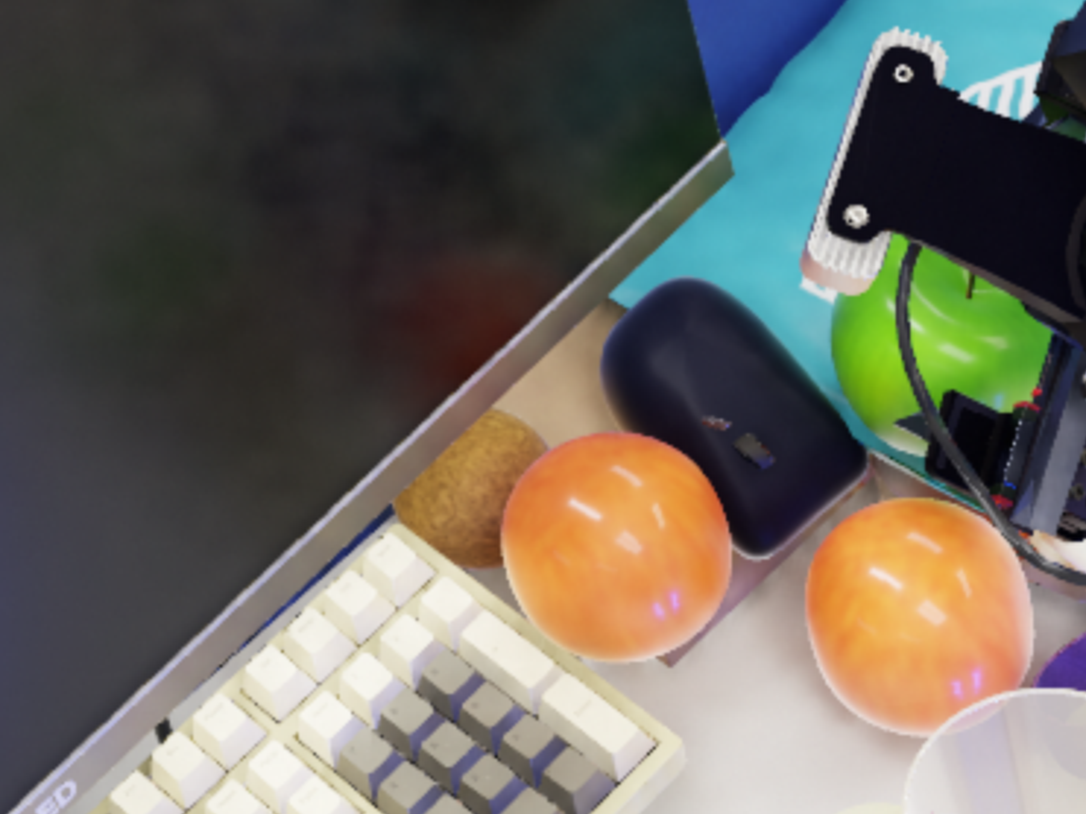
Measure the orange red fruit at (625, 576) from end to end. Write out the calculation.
Physical size ≈ 7.5 cm
Edge pixels: (579, 436), (652, 655)
Size in the image = √((652 - 579)² + (655 - 436)²) = 231 px
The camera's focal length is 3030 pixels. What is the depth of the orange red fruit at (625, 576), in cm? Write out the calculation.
Distance = focal length × physical size / size in the image = 3030 × 7.5 / 231 = 98.4 cm
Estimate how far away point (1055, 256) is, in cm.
89.2
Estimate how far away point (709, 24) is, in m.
1.15
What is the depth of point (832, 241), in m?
0.89
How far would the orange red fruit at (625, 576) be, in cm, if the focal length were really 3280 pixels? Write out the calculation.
Distance = focal length × physical size / size in the image = 3280 × 7.5 / 231 = 106.5 cm
